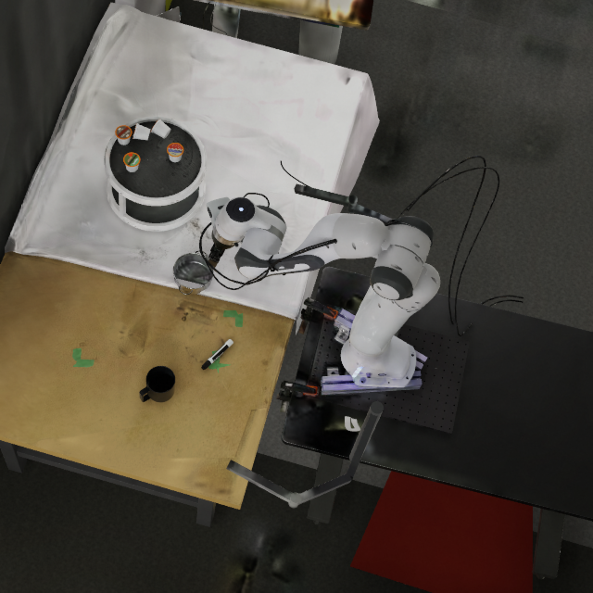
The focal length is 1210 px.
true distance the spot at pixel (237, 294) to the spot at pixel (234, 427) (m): 0.4
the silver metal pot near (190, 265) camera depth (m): 3.7
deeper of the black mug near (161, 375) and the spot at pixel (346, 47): spot at pixel (346, 47)
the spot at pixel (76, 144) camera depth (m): 3.8
